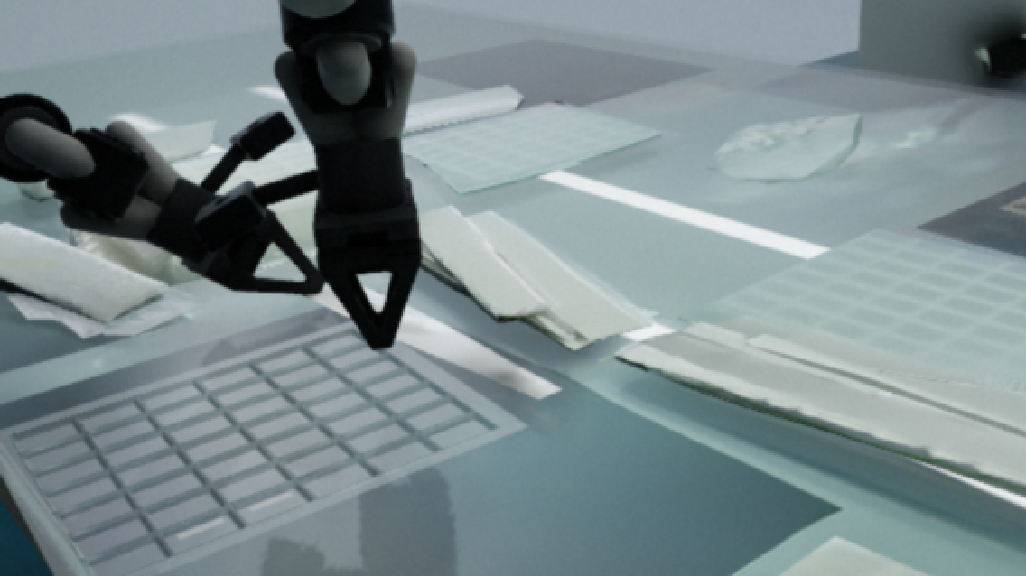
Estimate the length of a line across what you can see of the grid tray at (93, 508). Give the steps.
Actual size: about 27.3 cm
Edges: (27, 523), (431, 361)
Apparent size = sqrt((431 - 27)^2 + (523 - 361)^2) = 435 px
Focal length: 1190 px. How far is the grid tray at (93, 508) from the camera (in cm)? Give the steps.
Depth = focal length * actual size / apparent size = 1190 * 27.3 / 435 = 74.7 cm
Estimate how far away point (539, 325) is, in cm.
88.5
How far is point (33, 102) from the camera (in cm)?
84.7
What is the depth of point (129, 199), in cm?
87.2
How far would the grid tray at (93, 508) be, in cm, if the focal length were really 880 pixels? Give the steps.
Depth = focal length * actual size / apparent size = 880 * 27.3 / 435 = 55.2 cm
